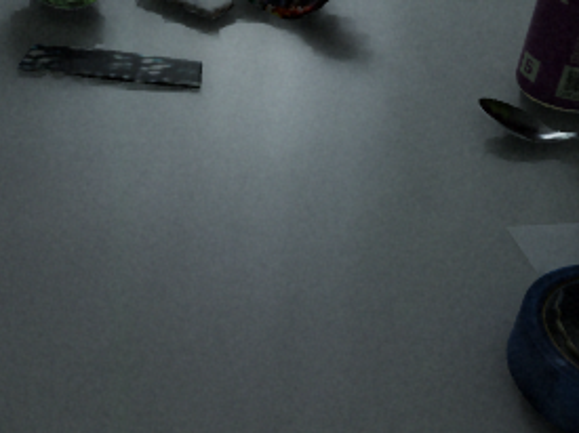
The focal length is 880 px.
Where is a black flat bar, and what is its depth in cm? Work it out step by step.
Pixel: (47, 64)
Edge pixels: (25, 55), (201, 75)
Apparent size = √((201 - 25)² + (75 - 55)²) = 177 px
Real size ≈ 10.9 cm
Depth = focal length × real size / apparent size = 880 × 10.9 / 177 = 54.2 cm
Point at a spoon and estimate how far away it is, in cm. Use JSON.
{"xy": [531, 129], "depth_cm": 55.1}
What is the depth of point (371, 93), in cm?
56.7
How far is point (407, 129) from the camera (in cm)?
53.7
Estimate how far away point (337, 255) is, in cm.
43.2
